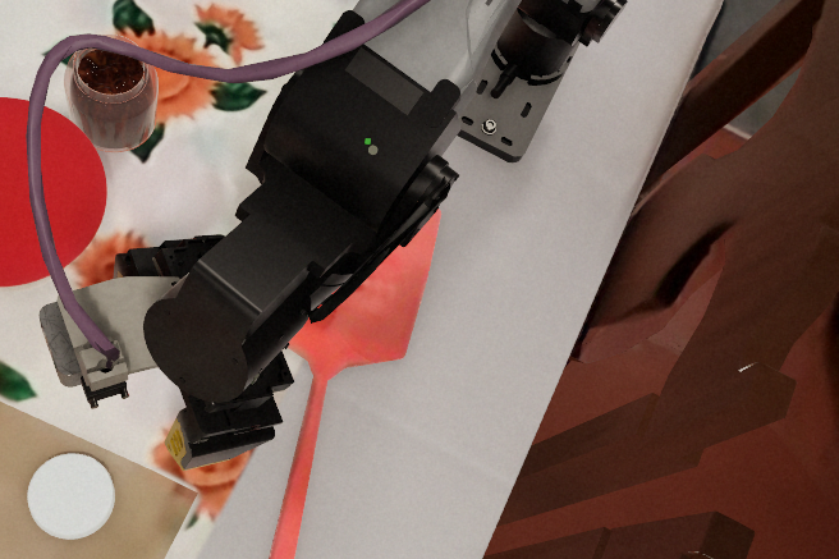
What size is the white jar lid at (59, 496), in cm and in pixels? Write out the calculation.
True size ≈ 5.7 cm
Edge pixels: (27, 496), (114, 496)
Size in pixels = 114 - 27 = 87 px
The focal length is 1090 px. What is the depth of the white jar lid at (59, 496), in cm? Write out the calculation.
Depth = focal length * true size / size in pixels = 1090 * 5.7 / 87 = 71.4 cm
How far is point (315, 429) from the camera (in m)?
0.779
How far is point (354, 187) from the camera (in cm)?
48.9
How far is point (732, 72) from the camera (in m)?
0.895
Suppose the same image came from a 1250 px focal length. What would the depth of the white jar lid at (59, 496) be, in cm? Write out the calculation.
Depth = focal length * true size / size in pixels = 1250 * 5.7 / 87 = 81.9 cm
